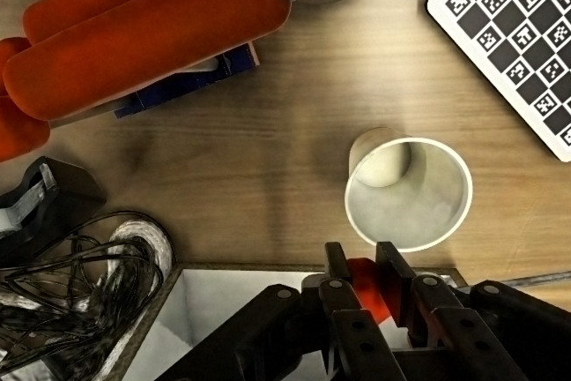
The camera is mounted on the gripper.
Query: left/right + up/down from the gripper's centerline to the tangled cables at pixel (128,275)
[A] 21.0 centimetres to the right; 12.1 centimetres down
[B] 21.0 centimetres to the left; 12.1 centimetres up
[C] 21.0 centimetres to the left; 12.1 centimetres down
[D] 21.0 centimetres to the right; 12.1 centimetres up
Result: C
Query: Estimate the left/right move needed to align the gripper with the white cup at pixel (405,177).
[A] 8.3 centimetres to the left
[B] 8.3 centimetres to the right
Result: B
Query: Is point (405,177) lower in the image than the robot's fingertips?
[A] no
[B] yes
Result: A
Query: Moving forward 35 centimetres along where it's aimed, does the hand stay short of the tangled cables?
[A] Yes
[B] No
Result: B
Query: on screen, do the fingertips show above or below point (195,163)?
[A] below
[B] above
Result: A
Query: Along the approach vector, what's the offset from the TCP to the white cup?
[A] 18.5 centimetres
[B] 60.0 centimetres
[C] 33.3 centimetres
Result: A
